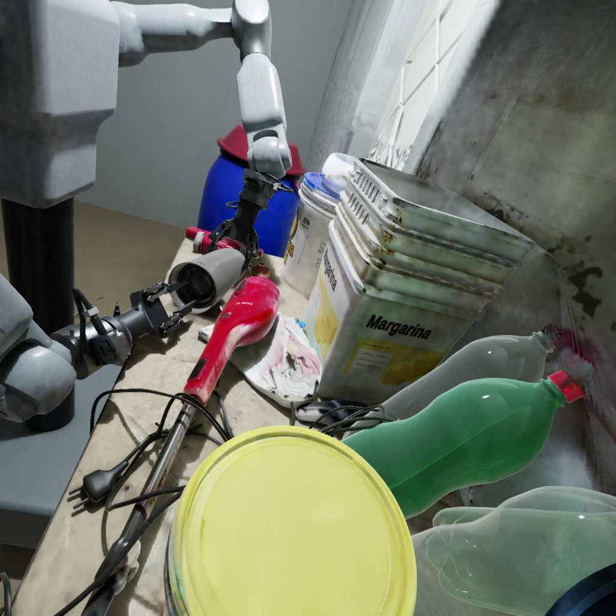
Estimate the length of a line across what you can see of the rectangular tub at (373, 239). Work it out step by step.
Real size ≈ 28.5 cm
Edges: (343, 208), (497, 288)
Apparent size = √((497 − 343)² + (288 − 208)²) = 174 px
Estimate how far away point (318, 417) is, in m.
0.597
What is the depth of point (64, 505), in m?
0.394
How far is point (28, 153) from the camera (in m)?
0.638
